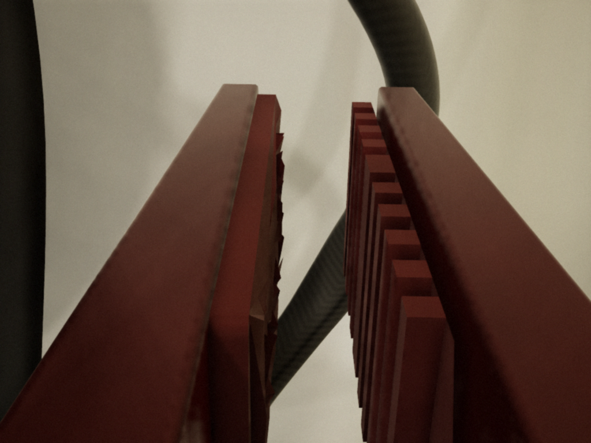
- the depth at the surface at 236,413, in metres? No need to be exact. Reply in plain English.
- Looking through the camera, the surface at 236,413 is about 0.03 m away.
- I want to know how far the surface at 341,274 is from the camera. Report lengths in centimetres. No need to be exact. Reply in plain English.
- The surface at 341,274 sits 16 cm from the camera.
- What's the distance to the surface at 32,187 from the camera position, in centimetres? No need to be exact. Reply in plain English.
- Measured from the camera, the surface at 32,187 is 5 cm away.
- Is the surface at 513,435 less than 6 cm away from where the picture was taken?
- Yes
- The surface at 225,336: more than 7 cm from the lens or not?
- No
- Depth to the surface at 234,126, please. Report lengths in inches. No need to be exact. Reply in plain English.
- From the viewpoint of this photo, the surface at 234,126 is 2 in away.
